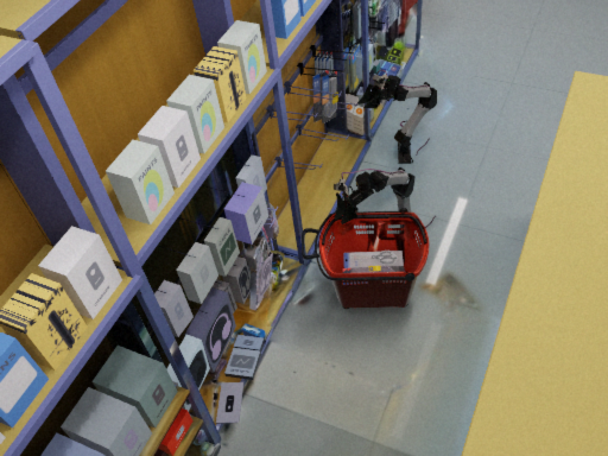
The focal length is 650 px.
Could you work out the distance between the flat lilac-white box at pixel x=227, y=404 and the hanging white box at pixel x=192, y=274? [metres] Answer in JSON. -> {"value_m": 0.76}
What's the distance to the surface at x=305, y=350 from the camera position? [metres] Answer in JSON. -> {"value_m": 3.07}
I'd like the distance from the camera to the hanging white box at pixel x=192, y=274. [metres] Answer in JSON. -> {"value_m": 2.40}
